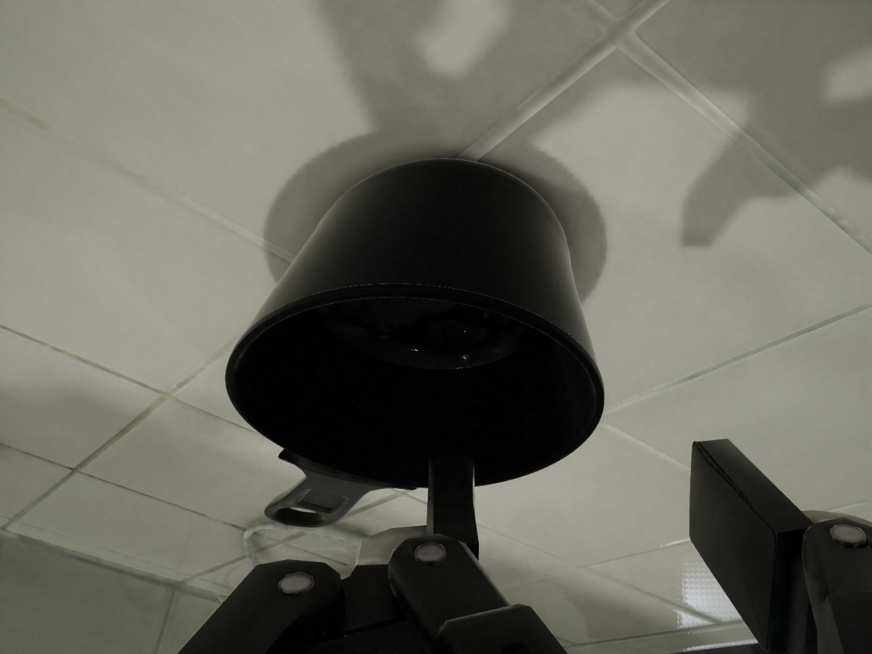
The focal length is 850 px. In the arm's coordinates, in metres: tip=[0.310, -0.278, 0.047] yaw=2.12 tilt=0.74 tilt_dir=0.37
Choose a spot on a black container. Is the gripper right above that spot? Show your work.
Black container: at (458, 332)
Going straight down, the gripper lands at: (582, 345)
Gap right in the image: about -0.030 m
Gap up in the image: about -0.045 m
Image right, in the arm's axes = (cos(yaw), sin(yaw)) = (cos(2.12), sin(2.12)) = (-0.522, 0.853)
Image up, in the arm's axes = (-sin(yaw), cos(yaw)) = (-0.853, -0.522)
Move = gap right * image right + gap up * image up = -0.030 * (-0.522, 0.853) + (-0.045) * (-0.853, -0.522) = (0.054, -0.002) m
Target = tip + move = (0.310, -0.278) + (0.054, -0.002) = (0.364, -0.280) m
Distance to move = sqrt(0.054^2 + (-0.002)^2) = 0.054 m
Lined up (within 0.02 m)? 0.054 >= 0.02, so no
